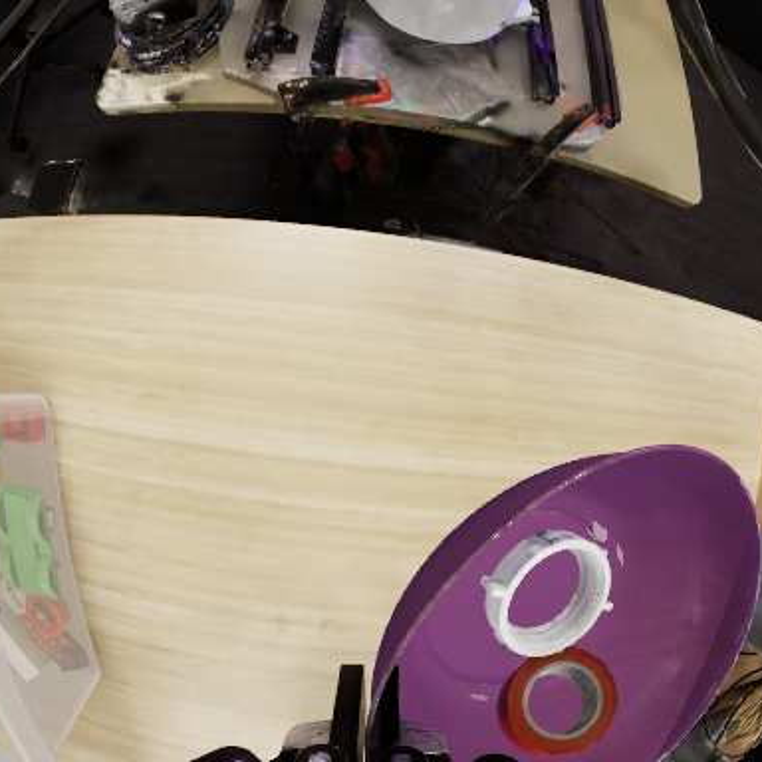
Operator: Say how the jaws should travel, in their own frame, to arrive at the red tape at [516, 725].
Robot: right by 2.2 inches, down by 1.6 inches and forward by 0.7 inches
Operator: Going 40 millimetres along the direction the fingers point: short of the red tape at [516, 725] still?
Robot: no
